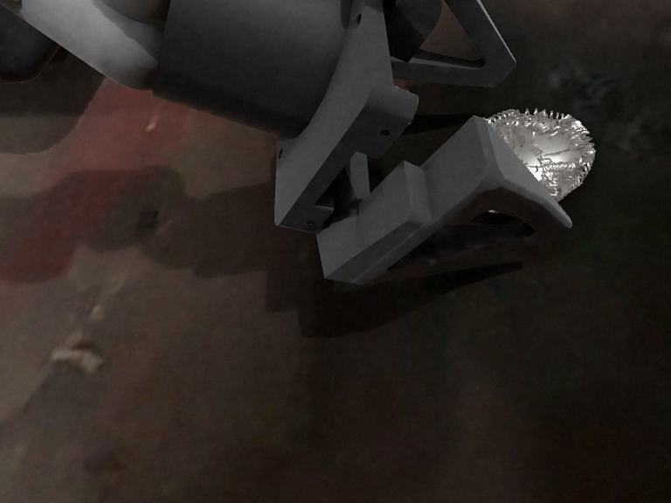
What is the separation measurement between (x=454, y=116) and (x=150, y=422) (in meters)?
0.224

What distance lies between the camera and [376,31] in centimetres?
11.3

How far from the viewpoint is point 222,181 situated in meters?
0.281

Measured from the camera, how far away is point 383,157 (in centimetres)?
24.8

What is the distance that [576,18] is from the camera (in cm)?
24.9

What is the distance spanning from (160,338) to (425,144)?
0.582 ft

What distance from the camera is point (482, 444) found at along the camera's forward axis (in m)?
0.170

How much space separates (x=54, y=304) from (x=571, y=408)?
0.941 feet

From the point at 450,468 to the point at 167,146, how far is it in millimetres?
267

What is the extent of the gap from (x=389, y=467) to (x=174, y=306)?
143mm

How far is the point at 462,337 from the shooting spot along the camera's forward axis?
7.51 inches

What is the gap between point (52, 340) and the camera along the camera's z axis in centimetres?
26.6

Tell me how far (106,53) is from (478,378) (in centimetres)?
17.2

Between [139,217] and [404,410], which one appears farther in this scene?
[139,217]

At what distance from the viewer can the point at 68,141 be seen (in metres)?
0.357

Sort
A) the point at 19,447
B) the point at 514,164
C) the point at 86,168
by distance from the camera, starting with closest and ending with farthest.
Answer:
the point at 514,164, the point at 19,447, the point at 86,168

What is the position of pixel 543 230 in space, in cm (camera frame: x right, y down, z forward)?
(7.4, -0.8, 16.0)

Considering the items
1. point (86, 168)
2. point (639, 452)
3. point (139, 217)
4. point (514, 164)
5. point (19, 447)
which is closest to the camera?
point (514, 164)

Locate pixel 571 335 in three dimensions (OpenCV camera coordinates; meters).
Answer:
(0.094, 0.033, 0.177)

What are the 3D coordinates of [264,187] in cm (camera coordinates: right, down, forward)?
(-4.2, -3.8, 26.7)

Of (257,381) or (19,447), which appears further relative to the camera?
(19,447)

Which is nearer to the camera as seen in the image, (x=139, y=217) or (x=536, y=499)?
(x=536, y=499)

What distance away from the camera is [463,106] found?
24.6cm
